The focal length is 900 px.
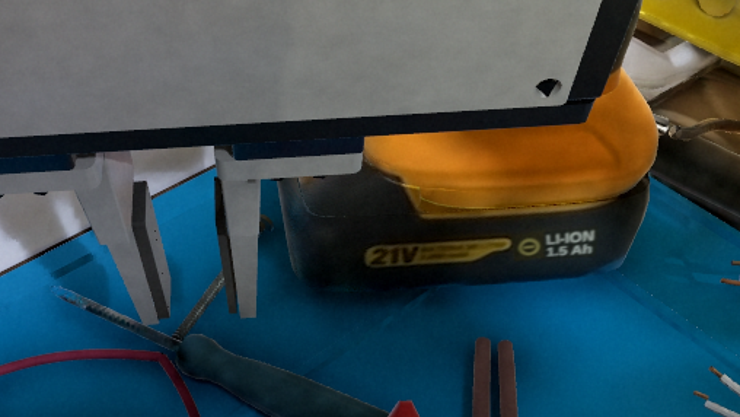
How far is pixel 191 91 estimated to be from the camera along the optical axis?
0.456 ft

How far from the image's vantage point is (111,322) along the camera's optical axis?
0.920 ft

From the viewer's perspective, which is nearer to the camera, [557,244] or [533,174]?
[533,174]

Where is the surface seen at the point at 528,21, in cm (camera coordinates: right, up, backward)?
(2.4, 2.8, -13.5)

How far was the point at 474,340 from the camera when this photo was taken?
285 mm

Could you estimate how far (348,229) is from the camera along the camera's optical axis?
26.9 cm

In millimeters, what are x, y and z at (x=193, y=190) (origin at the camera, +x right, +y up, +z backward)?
(-64, 7, -322)

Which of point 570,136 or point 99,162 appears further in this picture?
point 570,136

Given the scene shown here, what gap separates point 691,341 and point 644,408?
0.03m

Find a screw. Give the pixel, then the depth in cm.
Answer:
[220, 283], 29.2 cm

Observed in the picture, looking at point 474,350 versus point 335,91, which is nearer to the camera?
point 335,91

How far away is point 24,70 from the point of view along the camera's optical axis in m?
0.13

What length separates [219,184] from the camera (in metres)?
0.20

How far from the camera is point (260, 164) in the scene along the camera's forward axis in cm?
16.1

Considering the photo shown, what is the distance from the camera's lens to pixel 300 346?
0.914 ft

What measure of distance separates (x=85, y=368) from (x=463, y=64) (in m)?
0.18

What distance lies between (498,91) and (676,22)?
0.29 metres

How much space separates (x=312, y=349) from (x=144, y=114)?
0.15 metres
